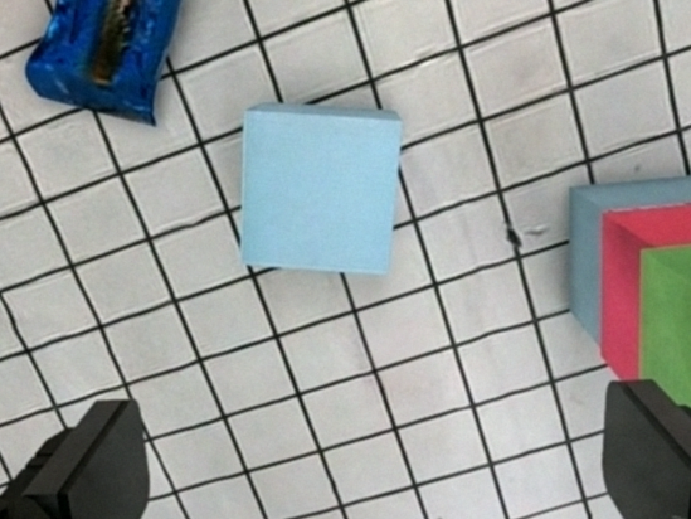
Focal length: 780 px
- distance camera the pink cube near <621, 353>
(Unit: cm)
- About 34.4 centimetres
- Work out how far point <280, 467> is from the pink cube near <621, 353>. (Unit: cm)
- About 22.2 centimetres
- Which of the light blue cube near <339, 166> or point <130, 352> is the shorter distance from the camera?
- The light blue cube near <339, 166>
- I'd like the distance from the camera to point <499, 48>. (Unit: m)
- About 0.412 metres
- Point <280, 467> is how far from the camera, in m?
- About 0.471 metres
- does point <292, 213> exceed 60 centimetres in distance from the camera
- No
